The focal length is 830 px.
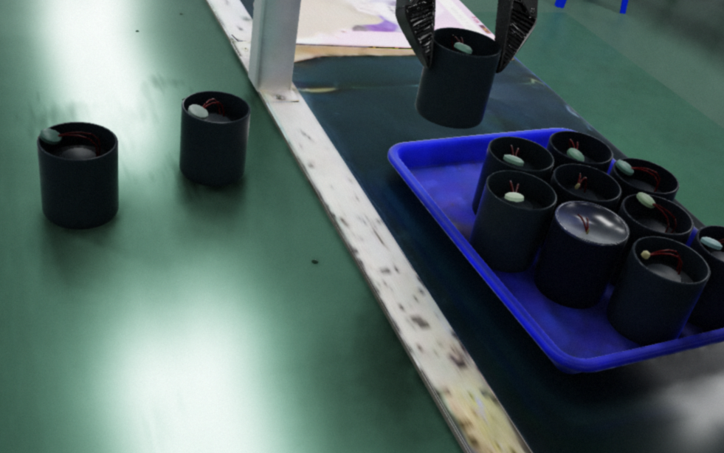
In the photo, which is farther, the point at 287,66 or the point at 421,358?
the point at 287,66

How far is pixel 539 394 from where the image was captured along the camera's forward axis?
616 mm

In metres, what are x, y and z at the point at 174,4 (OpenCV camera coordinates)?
(-0.254, -0.300, 1.120)

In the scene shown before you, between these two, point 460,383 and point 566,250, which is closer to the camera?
point 460,383

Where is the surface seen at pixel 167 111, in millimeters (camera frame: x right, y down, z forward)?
(-208, -123, 881)

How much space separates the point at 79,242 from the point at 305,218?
198mm

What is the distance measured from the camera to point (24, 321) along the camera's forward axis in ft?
1.97

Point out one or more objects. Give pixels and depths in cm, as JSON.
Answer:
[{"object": "post", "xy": [277, 60], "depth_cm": 92.8}, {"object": "black cylinder", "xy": [470, 82], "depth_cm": 69.7}]

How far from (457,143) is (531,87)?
0.846 feet

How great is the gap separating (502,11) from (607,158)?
0.623ft

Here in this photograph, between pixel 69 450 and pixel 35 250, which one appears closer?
pixel 69 450

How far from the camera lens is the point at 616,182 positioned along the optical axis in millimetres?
752

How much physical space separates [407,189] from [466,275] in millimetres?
136

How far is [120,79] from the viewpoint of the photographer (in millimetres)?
922

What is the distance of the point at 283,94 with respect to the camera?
94.1 cm

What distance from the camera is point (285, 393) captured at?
1.913 ft

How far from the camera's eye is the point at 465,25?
1211 millimetres

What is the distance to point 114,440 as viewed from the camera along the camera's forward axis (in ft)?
1.73
